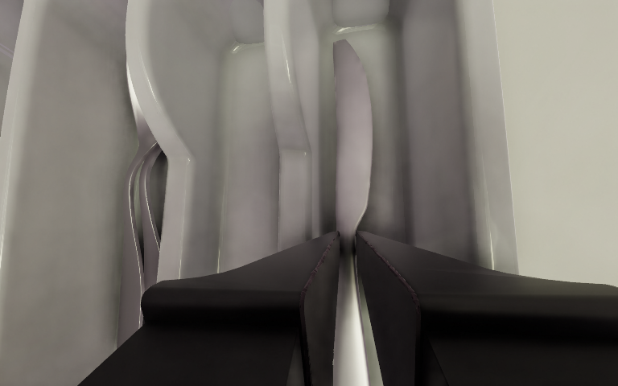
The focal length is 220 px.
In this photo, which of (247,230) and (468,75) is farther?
(247,230)

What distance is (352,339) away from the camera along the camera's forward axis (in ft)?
0.34

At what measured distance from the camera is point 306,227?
0.323 ft

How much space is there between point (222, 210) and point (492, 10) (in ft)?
0.47

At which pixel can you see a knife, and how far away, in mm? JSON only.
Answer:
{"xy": [347, 129], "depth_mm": 121}

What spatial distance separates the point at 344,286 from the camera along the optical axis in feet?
0.35

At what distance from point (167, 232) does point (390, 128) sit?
0.13 metres

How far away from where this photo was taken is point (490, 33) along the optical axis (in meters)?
0.06

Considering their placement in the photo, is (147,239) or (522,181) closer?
(522,181)

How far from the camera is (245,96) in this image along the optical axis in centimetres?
14.1

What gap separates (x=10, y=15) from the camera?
5.12 inches

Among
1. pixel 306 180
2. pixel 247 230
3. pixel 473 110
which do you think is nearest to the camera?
pixel 473 110

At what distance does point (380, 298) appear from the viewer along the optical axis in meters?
0.06

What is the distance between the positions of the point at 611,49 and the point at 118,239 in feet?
0.95

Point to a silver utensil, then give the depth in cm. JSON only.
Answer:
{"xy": [148, 236], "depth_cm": 12.9}

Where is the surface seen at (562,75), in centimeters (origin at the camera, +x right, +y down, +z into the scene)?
(12.8, -5.9, 11.0)

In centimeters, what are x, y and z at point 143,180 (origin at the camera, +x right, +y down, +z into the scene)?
(-9.7, -0.7, 12.8)

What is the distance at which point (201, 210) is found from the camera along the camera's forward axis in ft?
0.40

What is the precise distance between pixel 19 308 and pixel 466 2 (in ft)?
0.70
